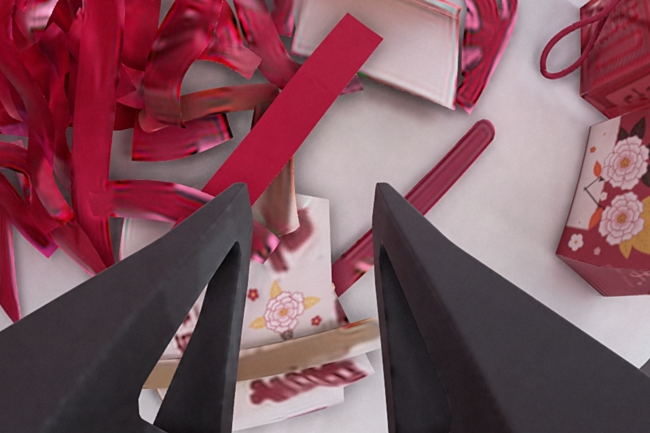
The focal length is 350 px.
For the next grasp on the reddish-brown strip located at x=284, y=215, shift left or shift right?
Left
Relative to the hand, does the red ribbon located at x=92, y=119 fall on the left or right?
Left
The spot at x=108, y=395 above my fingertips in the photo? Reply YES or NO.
NO
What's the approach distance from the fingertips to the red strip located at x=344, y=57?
7.7cm
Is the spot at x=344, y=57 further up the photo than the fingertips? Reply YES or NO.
YES
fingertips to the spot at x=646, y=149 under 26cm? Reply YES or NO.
YES
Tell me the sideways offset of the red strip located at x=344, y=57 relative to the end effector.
1.1cm right
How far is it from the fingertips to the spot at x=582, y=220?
17.7cm
